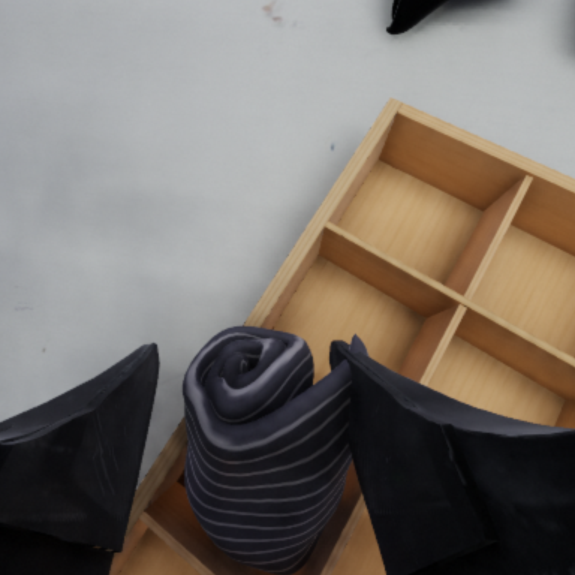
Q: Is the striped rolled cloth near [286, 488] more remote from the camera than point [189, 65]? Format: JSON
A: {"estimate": false}
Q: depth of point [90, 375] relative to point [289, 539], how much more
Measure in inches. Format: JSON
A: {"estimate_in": 2.4}
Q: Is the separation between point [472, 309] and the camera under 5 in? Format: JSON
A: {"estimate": false}
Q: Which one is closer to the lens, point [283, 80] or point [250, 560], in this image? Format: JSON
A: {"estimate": "point [250, 560]"}
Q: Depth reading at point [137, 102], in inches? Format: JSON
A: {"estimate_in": 9.8}
